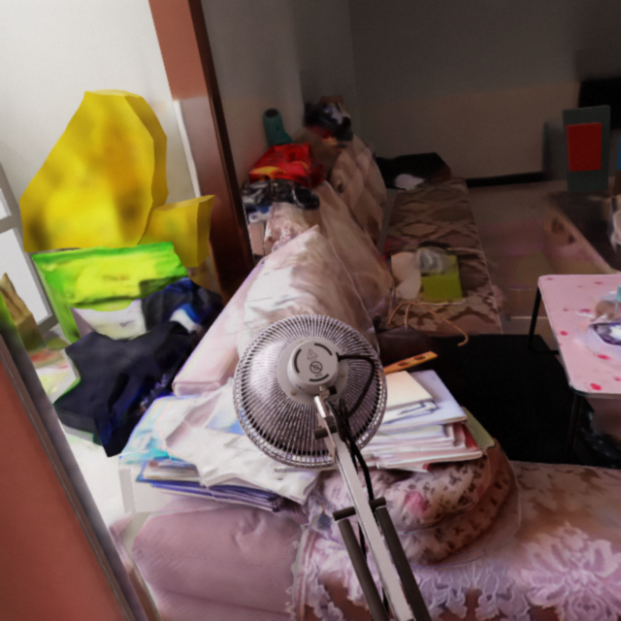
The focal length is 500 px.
Prompt: i need the depth for the pink folding lap table at (577, 294)
Response: Somewhere near 1399mm.

Prompt: How much greater is the camera distance to the black power cord at (361, 459) than to the spot at pixel (112, 568)?
Response: Close to 138mm.

Prompt: Identify the one closer to the camera: the spot at pixel (45, 558) or the cream booklet at (406, 394).
Response: It looks like the spot at pixel (45, 558) is nearer.

